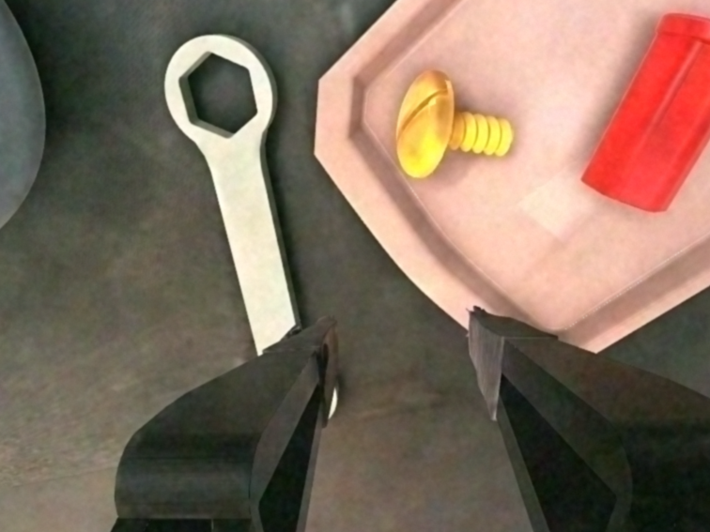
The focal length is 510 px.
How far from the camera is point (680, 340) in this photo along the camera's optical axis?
0.719 ft

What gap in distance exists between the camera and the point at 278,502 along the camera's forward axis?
0.104 m

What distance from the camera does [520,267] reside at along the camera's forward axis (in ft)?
0.672

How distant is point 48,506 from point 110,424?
0.082 metres

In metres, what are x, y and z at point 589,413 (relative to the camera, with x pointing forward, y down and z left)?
(0.078, 0.023, -0.036)

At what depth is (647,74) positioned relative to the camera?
159 millimetres

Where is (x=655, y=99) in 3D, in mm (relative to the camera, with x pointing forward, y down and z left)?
(155, -48, -87)

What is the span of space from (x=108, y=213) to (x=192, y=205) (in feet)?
0.115

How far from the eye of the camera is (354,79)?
0.172m

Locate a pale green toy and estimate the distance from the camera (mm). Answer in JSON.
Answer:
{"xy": [254, 255], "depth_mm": 201}

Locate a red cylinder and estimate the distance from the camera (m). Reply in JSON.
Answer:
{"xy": [671, 72], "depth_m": 0.152}

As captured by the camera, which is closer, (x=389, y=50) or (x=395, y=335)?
(x=389, y=50)

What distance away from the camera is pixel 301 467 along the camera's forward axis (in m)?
0.110

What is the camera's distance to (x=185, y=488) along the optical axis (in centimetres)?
6.9

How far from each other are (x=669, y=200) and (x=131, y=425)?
253mm

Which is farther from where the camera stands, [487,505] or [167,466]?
[487,505]

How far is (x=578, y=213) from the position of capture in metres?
0.195

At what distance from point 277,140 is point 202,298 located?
0.253 ft

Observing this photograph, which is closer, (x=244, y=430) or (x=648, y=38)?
(x=244, y=430)
